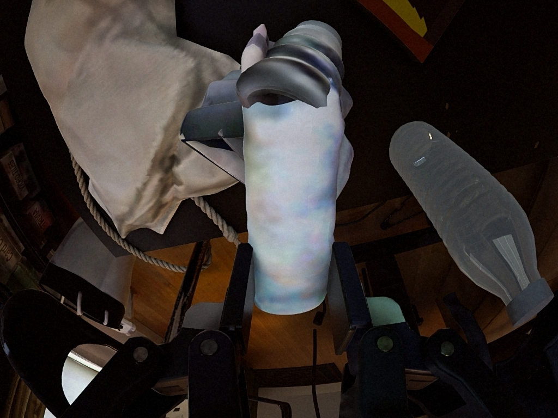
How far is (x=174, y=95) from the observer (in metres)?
0.154

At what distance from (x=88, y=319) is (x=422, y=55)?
79.73 inches

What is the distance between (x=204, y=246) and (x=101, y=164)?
0.780 feet

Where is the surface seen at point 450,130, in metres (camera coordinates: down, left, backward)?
(-0.086, -0.190, -0.209)

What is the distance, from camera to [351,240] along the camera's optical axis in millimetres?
955

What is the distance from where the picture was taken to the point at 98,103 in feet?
0.491

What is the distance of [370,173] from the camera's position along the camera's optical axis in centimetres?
24.9

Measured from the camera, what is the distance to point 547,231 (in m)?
0.349

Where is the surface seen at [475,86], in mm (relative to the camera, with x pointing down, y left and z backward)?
(-131, -211, -173)

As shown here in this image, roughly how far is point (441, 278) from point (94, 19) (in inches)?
63.88

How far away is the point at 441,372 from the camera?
0.042m

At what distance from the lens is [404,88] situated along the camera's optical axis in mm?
189

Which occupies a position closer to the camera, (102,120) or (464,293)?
(102,120)

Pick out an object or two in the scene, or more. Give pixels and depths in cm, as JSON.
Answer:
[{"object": "twisted cord", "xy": [208, 210], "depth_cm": 27.4}, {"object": "bottle", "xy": [487, 249], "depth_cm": 9.4}]

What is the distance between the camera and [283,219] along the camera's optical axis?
7.8 cm

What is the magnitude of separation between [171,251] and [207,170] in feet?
3.163

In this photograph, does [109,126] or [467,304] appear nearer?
[109,126]

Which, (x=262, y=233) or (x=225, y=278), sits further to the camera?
(x=225, y=278)
